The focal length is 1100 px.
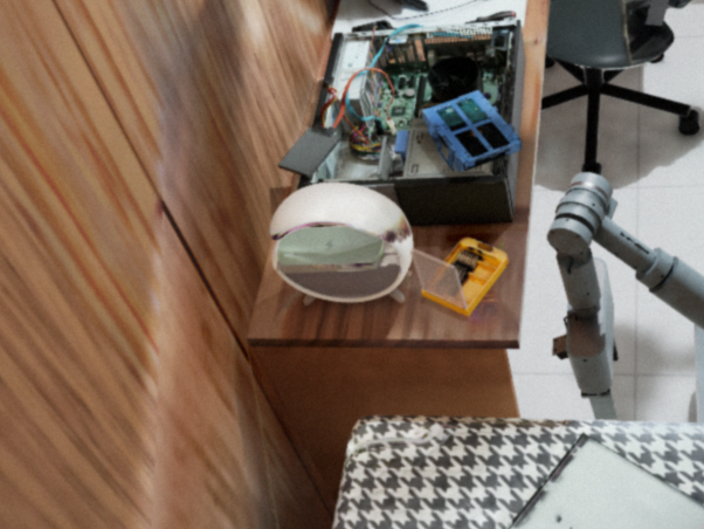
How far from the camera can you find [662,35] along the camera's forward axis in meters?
2.60

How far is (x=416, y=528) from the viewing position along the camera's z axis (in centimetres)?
170.3

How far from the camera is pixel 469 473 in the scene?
1745mm

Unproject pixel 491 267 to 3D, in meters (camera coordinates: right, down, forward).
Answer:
(0.233, 0.005, 1.830)

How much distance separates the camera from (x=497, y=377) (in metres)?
1.86

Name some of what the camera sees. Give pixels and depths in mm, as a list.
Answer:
- white clock (344, 249): 1783 mm
- screwdriver bit case (462, 289): 1747 mm
- grey solid state drive (309, 149): 1966 mm
- houndstooth bed cover (449, 481): 1742 mm

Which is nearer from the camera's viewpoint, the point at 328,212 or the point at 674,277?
the point at 674,277

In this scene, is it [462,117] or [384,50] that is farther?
[384,50]

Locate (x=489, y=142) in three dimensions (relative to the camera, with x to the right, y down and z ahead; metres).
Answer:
(0.231, -0.205, 1.850)

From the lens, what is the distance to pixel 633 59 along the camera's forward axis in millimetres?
2578

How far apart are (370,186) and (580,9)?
1.08m

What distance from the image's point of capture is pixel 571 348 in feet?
4.41

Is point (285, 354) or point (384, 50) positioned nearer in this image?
point (285, 354)

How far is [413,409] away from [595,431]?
366 millimetres

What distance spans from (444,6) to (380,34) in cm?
23.7

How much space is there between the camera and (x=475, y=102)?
192.0 cm

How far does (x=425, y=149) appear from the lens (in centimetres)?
192.1

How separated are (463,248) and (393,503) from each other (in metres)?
0.45
